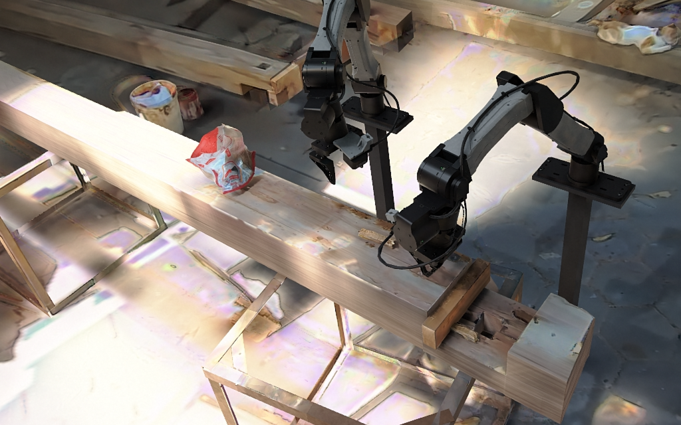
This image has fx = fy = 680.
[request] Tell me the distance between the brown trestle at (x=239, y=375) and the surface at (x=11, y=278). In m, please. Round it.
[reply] 1.5 m
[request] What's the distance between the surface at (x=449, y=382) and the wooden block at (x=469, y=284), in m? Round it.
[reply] 0.7 m
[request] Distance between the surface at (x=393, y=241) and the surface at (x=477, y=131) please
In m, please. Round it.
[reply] 0.4 m
